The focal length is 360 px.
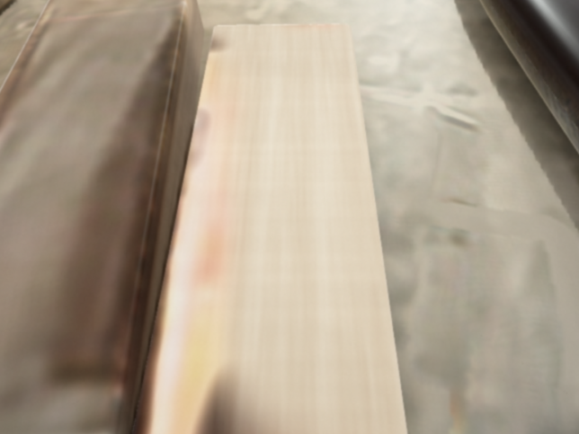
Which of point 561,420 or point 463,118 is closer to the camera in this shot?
point 561,420

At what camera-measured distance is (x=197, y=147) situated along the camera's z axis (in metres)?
0.096

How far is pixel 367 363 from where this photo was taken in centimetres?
6.6

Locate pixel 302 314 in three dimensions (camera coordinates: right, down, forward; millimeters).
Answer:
(3, 19, 71)

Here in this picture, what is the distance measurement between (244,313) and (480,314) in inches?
2.49

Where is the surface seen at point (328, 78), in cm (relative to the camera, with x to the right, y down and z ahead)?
(1.2, -4.1, 11.0)

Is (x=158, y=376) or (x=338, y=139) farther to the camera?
(x=338, y=139)

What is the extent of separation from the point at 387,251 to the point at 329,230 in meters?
0.031

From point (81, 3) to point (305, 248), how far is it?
12.8 cm

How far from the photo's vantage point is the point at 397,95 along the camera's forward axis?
0.140 m

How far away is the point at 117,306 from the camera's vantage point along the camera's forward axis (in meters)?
0.073

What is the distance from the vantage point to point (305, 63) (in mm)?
114

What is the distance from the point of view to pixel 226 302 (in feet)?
0.239

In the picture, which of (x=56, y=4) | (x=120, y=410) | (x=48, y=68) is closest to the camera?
(x=120, y=410)

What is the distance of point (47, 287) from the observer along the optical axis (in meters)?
0.076

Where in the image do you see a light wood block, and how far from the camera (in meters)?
(243,354), 0.067 meters

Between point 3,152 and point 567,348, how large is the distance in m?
0.152

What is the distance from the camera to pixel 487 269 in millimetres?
100
